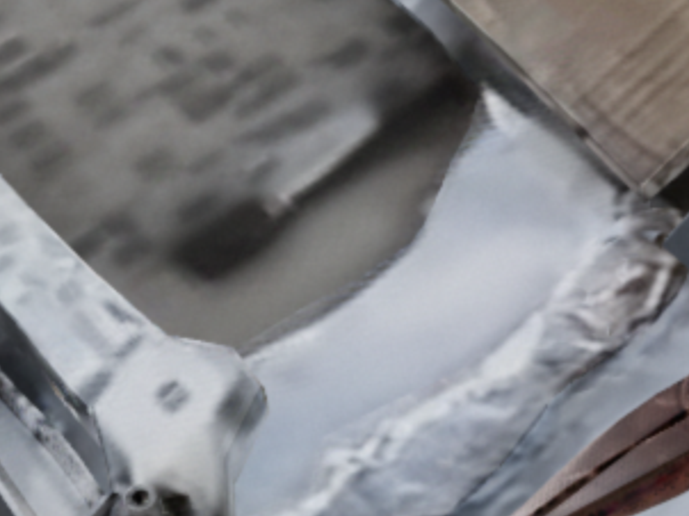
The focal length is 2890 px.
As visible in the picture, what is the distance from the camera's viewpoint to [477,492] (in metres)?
0.819

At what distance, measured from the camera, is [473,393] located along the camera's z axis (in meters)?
0.837

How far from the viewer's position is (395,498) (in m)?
0.812

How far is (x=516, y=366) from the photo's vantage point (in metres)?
0.842

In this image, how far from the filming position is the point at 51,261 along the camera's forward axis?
32.45 inches

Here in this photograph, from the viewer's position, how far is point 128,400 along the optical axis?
2.451ft

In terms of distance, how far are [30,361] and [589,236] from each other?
0.577 feet

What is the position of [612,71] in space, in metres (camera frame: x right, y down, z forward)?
(0.084, -0.058, 0.905)

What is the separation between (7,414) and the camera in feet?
2.632

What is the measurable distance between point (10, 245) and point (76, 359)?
2.50 inches

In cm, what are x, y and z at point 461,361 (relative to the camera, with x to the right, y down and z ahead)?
(3.4, 3.0, 84.8)

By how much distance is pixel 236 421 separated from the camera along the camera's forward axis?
0.735m

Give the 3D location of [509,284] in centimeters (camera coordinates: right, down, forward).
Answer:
(5.0, 0.8, 86.7)

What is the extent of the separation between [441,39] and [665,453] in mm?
335

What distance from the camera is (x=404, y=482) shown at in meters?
0.817
